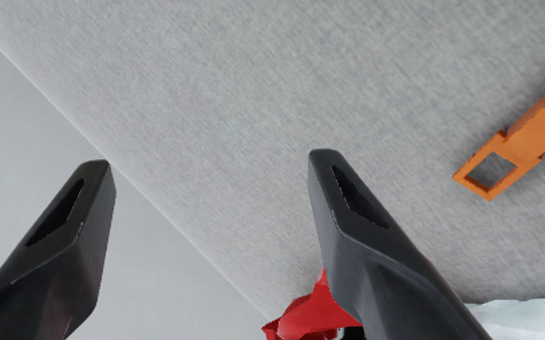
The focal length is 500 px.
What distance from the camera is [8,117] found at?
1.920 ft

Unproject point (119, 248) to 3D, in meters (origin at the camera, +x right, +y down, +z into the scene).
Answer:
(-0.193, 0.099, 0.620)

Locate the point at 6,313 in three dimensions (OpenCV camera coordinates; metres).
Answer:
(-0.034, 0.018, 0.061)

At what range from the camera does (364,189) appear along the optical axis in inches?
3.30

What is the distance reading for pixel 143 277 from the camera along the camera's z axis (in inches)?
24.69

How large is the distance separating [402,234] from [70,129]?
61.8 centimetres

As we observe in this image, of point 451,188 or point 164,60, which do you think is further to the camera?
point 164,60

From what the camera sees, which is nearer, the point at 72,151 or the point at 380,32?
the point at 380,32

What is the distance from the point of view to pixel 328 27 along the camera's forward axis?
0.18 m

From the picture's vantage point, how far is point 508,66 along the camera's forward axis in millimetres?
157

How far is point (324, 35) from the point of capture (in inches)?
7.17

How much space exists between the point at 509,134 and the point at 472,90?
0.058 ft

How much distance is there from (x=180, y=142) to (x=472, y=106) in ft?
0.54

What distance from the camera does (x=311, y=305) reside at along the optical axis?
0.819 feet

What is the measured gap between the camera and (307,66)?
195 mm

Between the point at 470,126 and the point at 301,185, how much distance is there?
0.299 ft

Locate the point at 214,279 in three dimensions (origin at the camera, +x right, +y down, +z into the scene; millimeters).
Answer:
(-79, 149, 679)

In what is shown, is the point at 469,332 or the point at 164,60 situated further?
the point at 164,60

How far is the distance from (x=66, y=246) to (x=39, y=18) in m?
0.26

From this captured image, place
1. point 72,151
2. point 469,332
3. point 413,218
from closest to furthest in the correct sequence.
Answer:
point 469,332 < point 413,218 < point 72,151

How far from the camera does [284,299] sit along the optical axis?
1.194 feet

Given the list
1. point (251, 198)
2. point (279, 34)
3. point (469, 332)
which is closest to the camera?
point (469, 332)

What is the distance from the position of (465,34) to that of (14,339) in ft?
0.48
